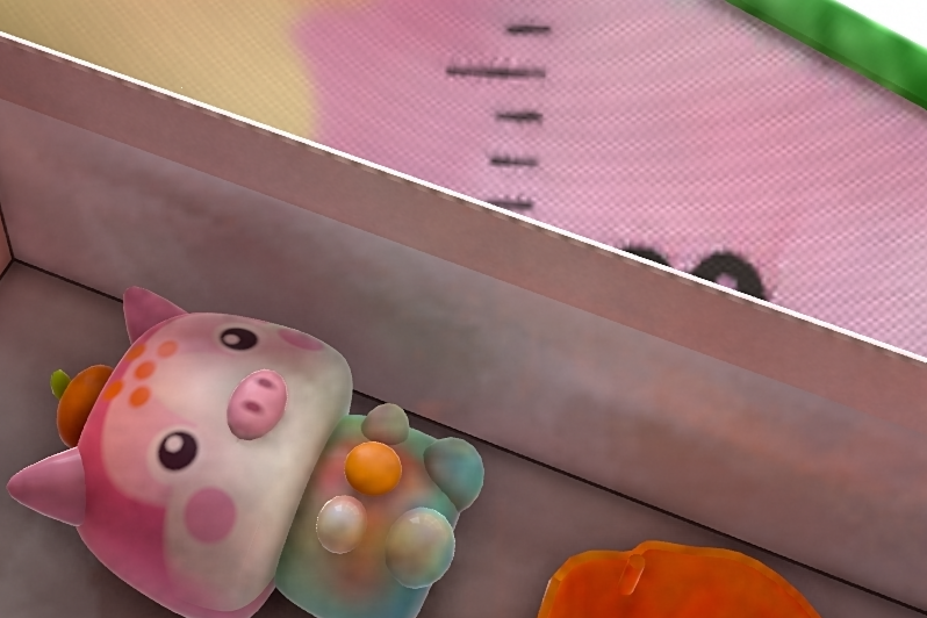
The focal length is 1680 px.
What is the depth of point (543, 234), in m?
0.249
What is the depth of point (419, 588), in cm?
26.0
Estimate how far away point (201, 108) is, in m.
0.262
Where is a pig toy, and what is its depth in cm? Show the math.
Pixel: (280, 489)
Endpoints: (85, 369), (426, 596)
Size in the image = sqrt((426 - 85)**2 + (596 - 369)**2) = 410 px
Physical size ~ 6.7 cm
Depth = focal length * physical size / size in the image = 1680 * 6.7 / 410 = 27.5 cm
